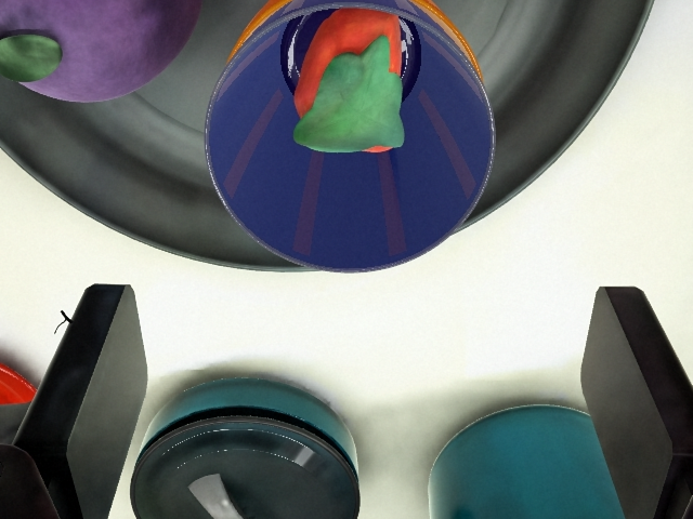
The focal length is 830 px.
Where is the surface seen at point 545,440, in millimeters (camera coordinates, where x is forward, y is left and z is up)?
(392, -94, -85)

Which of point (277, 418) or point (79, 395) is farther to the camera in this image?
point (277, 418)

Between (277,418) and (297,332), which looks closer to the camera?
(297,332)

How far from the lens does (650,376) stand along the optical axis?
113 mm

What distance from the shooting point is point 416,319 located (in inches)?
15.42

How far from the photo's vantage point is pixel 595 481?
0.373 metres

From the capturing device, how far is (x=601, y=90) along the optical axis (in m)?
0.293

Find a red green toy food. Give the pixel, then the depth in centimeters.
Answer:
(353, 69), 24.0 centimeters

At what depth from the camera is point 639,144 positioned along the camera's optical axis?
344mm

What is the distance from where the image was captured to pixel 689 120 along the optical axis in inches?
13.31

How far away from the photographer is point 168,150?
336 mm

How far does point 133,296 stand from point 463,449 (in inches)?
11.99

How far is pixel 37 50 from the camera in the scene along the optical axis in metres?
0.231

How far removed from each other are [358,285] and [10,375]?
17.0cm

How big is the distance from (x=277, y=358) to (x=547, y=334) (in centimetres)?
13.0

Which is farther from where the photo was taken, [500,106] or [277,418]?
[277,418]

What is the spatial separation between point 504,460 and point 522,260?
3.73 inches

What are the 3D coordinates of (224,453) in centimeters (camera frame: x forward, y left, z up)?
(38.6, 5.6, -9.0)
